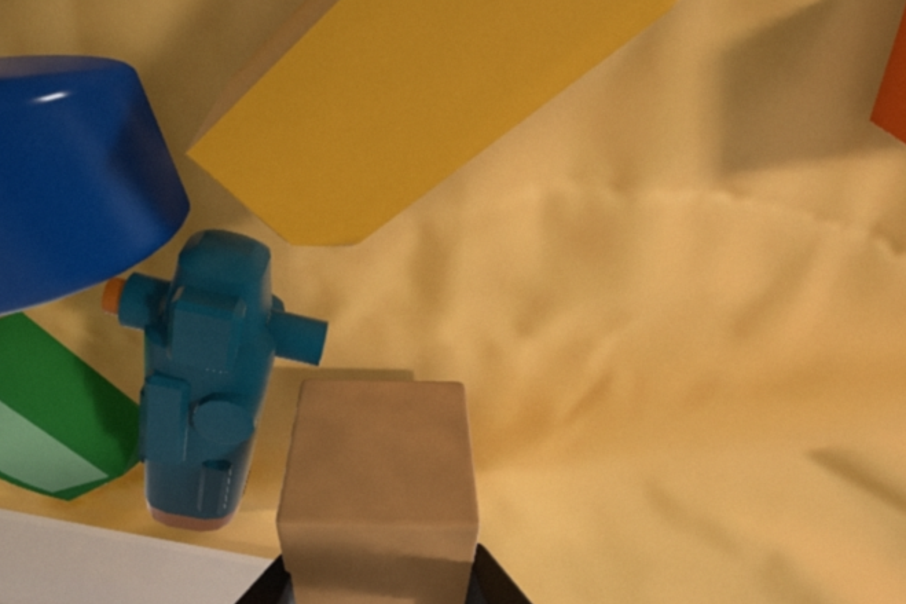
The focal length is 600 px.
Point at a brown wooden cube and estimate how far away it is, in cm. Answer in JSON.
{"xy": [391, 546], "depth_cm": 8.9}
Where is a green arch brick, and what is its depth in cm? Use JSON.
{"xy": [11, 428], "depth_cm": 10.6}
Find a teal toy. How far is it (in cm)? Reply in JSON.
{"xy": [191, 379], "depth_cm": 9.3}
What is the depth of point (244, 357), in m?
0.092
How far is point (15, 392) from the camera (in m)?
0.103
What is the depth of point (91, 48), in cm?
8.3
